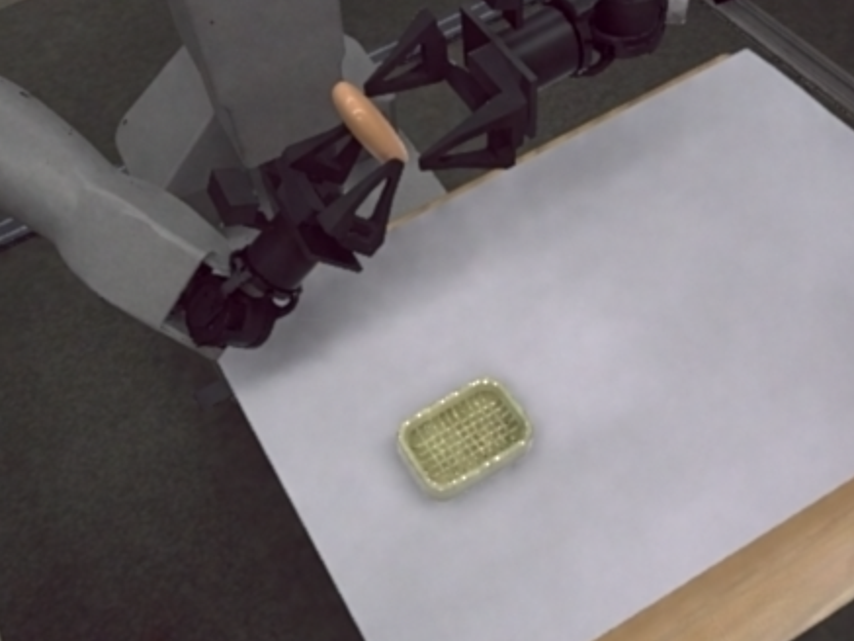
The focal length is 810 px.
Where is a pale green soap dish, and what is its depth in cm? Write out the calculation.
Pixel: (464, 438)
Edges: (410, 471), (519, 405)
Size in the image = √((519 − 410)² + (471 − 405)²) = 127 px
Actual size ≈ 12.7 cm
Depth = focal length × actual size ÷ size in the image = 810 × 12.7 ÷ 127 = 81.0 cm
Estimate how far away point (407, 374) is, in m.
0.876
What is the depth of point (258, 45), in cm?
99.4
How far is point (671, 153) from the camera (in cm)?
99.4
